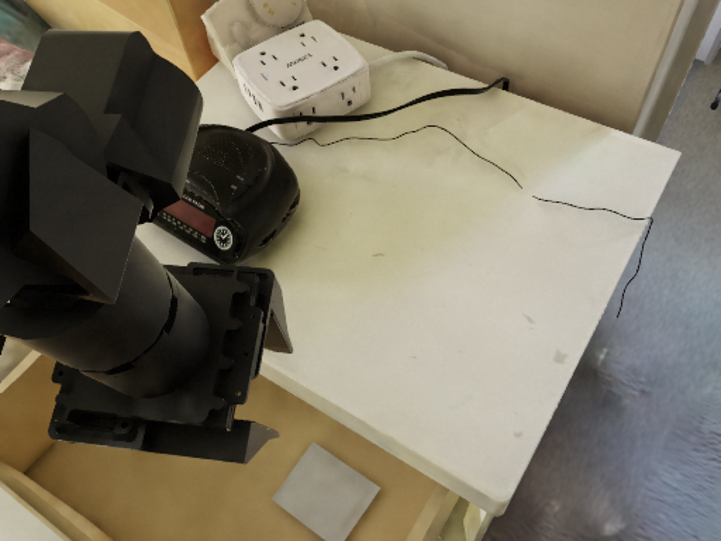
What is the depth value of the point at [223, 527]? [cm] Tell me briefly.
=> Roughly 58.7 cm.
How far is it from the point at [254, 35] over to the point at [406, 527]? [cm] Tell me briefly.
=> Close to 49.5 cm.
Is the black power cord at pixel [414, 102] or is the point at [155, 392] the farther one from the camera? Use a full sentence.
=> The more distant is the black power cord at pixel [414, 102].
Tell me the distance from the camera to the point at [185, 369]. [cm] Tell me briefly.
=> 29.9 cm, roughly.
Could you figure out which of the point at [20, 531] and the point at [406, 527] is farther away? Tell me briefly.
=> Probably the point at [406, 527].
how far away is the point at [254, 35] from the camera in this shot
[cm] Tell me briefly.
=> 64.0 cm, roughly.
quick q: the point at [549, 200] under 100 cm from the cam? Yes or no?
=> Yes
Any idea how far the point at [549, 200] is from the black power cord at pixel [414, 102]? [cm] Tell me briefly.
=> Roughly 14.7 cm in a straight line.
